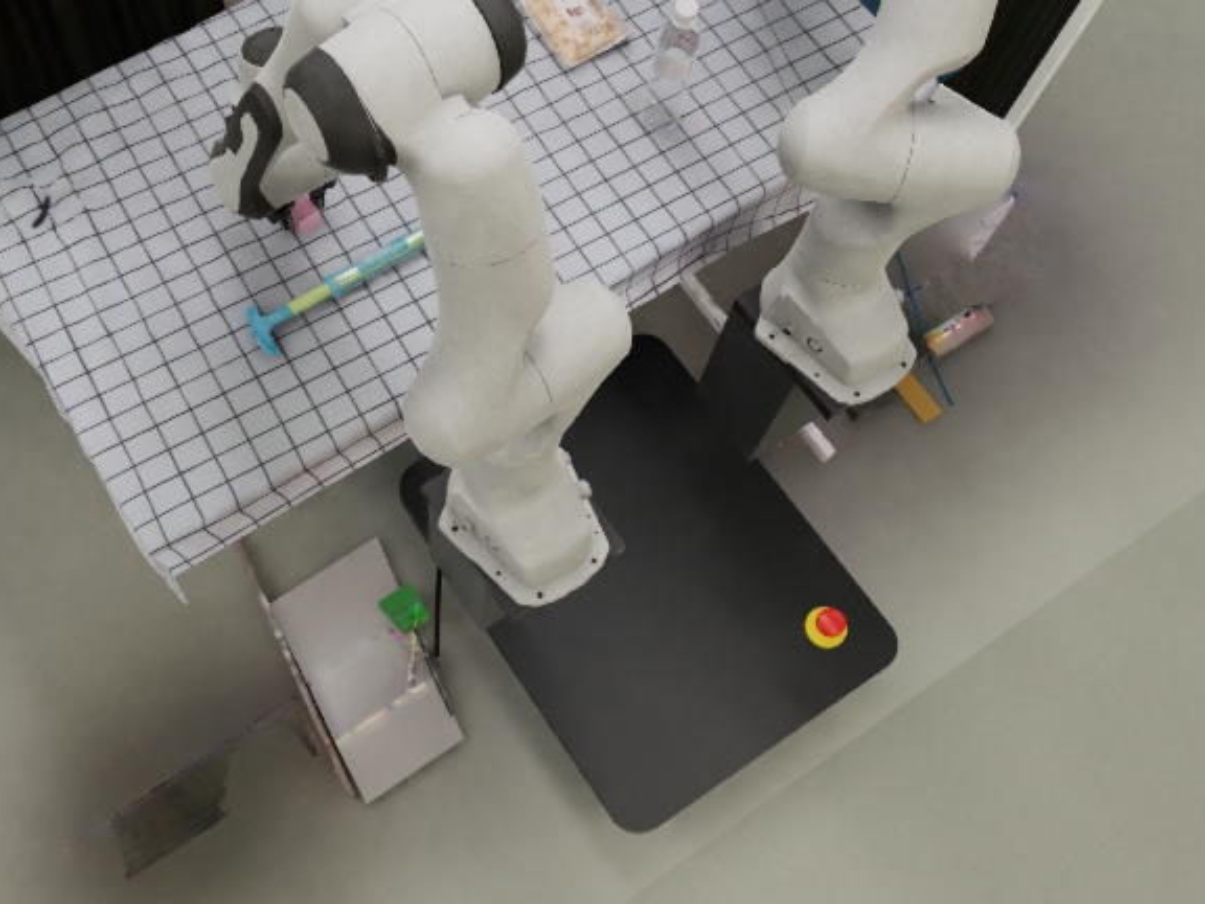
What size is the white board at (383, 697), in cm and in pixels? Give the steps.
Actual size ≈ 38.6 cm
Opposite edges: (322, 569), (417, 769)
Apparent size = sqrt((417 - 322)^2 + (769 - 569)^2) = 221 px
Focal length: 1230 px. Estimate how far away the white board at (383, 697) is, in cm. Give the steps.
Distance = focal length * actual size / apparent size = 1230 * 38.6 / 221 = 214.8 cm
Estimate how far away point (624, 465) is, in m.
2.123
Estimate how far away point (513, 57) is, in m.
1.041
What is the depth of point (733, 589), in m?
2.039
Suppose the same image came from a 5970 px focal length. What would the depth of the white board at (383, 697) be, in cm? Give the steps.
Distance = focal length * actual size / apparent size = 5970 * 38.6 / 221 = 1042.7 cm
